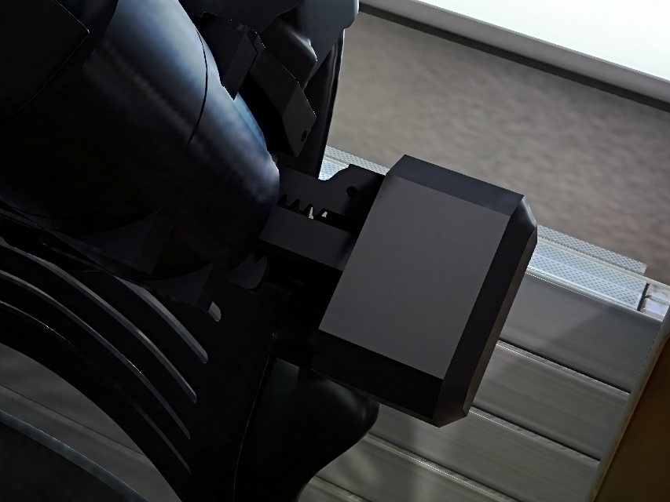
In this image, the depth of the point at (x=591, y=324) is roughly 87.3 centimetres.
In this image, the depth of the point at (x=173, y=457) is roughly 60.8 centimetres.
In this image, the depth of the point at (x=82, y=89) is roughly 17.4 centimetres.
